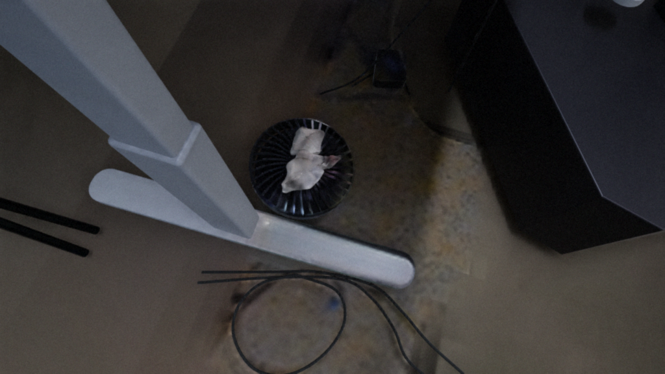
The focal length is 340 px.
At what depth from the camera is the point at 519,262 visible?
692 millimetres

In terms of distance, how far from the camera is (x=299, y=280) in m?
0.67

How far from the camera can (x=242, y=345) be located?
0.62m

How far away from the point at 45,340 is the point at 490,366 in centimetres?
80.7

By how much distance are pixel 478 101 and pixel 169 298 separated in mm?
744

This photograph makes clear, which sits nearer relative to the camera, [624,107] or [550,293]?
[624,107]

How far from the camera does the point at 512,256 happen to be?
2.283 feet

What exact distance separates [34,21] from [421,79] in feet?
2.57

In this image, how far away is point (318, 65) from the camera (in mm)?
844

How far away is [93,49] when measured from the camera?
203 mm

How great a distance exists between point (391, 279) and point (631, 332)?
47.3cm

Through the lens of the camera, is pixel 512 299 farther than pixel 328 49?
No

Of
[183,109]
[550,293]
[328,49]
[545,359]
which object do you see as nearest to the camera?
[545,359]

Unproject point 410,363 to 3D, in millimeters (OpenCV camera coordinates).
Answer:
(139, 318, 614)

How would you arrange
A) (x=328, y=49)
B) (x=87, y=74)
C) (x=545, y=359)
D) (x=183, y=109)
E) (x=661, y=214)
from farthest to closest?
(x=328, y=49)
(x=183, y=109)
(x=545, y=359)
(x=661, y=214)
(x=87, y=74)

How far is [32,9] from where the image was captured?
166mm

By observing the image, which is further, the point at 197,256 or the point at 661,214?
the point at 197,256

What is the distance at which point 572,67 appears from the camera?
21.86 inches

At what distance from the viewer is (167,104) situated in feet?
0.94

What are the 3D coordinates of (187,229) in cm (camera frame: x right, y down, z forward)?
(-29.4, 8.6, 69.3)

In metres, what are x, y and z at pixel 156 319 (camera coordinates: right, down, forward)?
(-0.327, 0.245, 0.634)

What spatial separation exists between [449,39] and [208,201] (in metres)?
0.68

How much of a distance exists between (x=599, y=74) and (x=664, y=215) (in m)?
0.24
